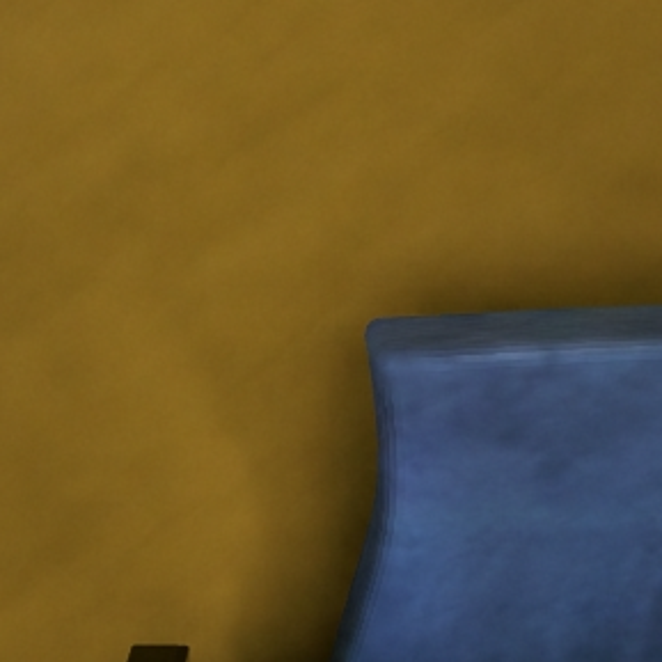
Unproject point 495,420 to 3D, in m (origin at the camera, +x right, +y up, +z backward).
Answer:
(0.017, -0.009, -0.137)

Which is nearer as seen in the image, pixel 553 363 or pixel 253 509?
pixel 553 363

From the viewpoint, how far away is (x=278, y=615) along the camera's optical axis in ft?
0.559

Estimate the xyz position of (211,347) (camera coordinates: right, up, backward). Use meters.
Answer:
(-0.015, -0.002, -0.162)

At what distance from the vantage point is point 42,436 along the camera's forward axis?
0.538 feet

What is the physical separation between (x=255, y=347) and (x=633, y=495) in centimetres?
4.9

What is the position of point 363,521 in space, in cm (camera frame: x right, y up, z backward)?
(0.4, -2.5, -16.8)

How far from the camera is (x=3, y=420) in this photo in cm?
16.3

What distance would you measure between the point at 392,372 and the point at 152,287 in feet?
0.137

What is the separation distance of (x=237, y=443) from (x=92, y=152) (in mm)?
40

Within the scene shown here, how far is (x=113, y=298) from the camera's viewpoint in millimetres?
161

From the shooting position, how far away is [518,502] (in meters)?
0.146

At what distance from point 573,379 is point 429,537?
1.04 inches

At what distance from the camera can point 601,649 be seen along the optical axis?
0.156 meters

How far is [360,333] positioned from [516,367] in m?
0.034

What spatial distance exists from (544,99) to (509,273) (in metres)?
0.021

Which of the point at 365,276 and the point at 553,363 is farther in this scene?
the point at 365,276

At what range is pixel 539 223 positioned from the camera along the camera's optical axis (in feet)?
0.526

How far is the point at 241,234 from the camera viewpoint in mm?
159

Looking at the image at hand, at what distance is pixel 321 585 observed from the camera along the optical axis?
0.170 metres
